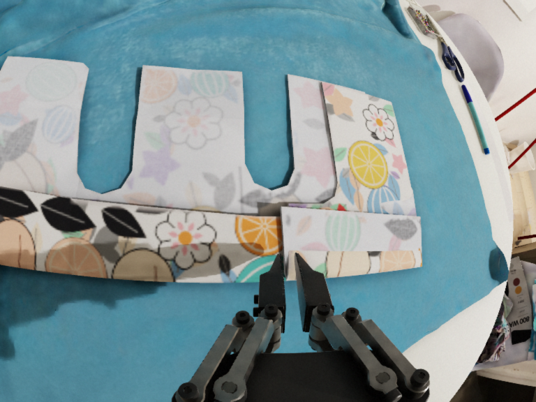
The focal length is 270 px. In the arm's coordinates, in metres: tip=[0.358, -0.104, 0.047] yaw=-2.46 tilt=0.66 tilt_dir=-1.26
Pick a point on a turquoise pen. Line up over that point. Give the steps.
Turquoise pen: at (484, 140)
Spot straight below the gripper: (280, 255)
Gap right in the picture ≈ 0.386 m
Gap up in the picture ≈ 0.177 m
Picture right, in the arm's axes = (cos(yaw), sin(yaw)) = (cos(-2.46), sin(-2.46)) = (-0.777, -0.630)
Picture up, in the arm's axes = (-sin(yaw), cos(yaw)) = (0.630, -0.777)
Move = gap right × picture right + gap up × picture up = 0.386 × (-0.777, -0.630) + 0.177 × (0.630, -0.777) = (-0.188, -0.381) m
New position = tip + move = (0.358, -0.104) + (-0.188, -0.381) = (0.170, -0.485) m
Length of the move = √((-0.188)² + (-0.381)²) = 0.425 m
Lined up before the move (within 0.02 m)? 0.425 ≥ 0.02, so no
